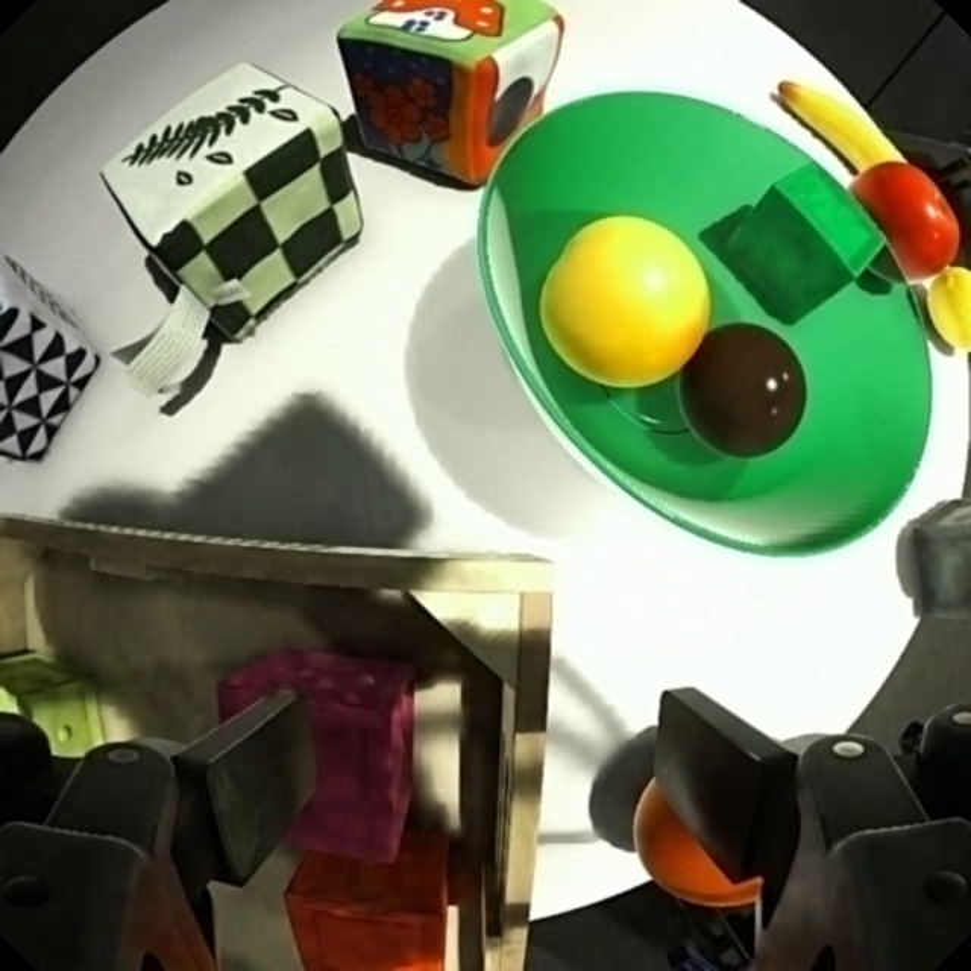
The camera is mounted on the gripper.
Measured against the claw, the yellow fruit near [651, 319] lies right.
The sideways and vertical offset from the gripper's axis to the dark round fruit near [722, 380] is 0.078 meters right and 0.091 meters up.
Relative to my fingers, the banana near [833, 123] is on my right.
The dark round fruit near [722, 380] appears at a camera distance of 0.133 meters.
